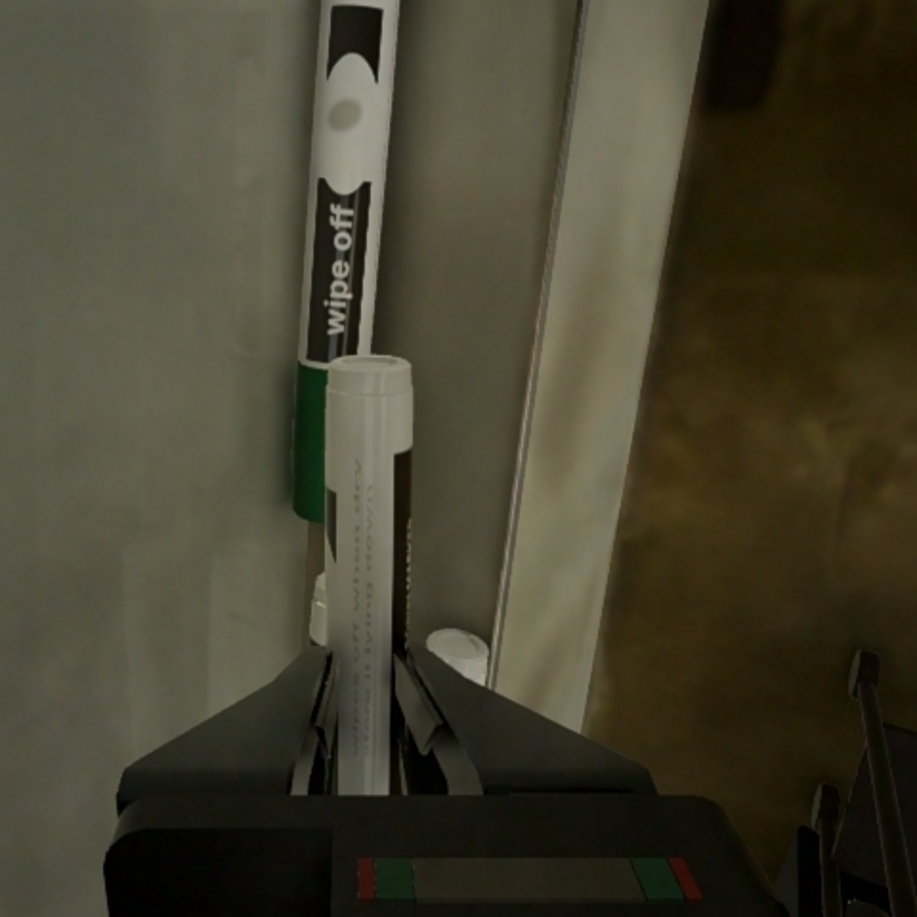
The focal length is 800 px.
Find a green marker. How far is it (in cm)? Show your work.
Pixel: (333, 176)
Edges: (309, 180), (383, 186)
Size in the image = √((383 - 309)² + (186 - 180)²) = 74 px
True size ≈ 1.7 cm
Distance from the camera = focal length × true size / size in the image = 800 × 1.7 / 74 = 18.4 cm
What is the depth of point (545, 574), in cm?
64.0
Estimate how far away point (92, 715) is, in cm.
15.7
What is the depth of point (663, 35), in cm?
64.3
